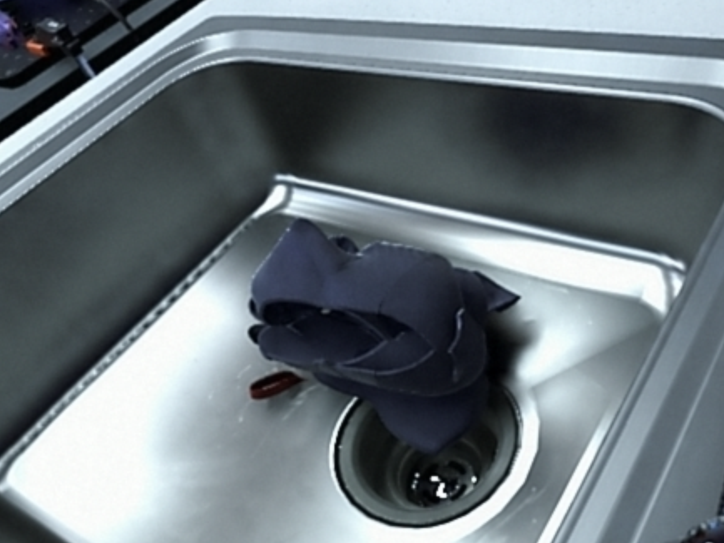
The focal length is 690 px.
How far from the camera would you say the dark cloth is, in cm?

35.1 cm

the dark cloth, width
[cm]

14.9 cm

